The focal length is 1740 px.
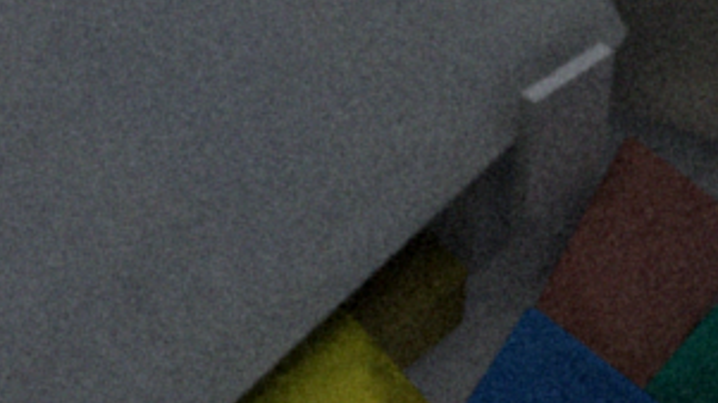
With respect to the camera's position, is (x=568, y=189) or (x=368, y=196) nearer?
(x=368, y=196)

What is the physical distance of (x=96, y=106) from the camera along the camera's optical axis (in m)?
0.310

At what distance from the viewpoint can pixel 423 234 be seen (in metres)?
0.377

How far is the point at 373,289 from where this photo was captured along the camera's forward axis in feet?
1.197

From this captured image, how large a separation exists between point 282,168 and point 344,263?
0.074 feet

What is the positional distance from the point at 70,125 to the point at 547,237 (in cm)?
12.1

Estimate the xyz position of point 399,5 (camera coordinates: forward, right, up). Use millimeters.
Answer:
(346, 8, 39)

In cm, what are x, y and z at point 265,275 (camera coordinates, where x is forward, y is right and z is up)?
(32.7, -1.8, -1.4)

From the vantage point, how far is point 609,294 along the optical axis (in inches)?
14.07

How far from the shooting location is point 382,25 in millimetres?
344

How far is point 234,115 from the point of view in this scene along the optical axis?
325 millimetres

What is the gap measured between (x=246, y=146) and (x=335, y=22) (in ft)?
0.104

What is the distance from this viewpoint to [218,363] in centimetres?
32.0

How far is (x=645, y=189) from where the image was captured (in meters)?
0.380

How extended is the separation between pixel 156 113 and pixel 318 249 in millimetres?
42

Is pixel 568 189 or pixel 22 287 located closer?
pixel 22 287

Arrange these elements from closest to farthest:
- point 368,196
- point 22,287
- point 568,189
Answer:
point 22,287
point 368,196
point 568,189

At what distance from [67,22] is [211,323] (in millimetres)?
61

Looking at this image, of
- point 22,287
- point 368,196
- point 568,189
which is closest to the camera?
point 22,287

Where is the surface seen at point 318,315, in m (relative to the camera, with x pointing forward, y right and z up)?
(0.332, -0.008, -0.022)

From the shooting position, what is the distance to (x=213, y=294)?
32.1 centimetres

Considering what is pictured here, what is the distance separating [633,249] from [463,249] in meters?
0.039
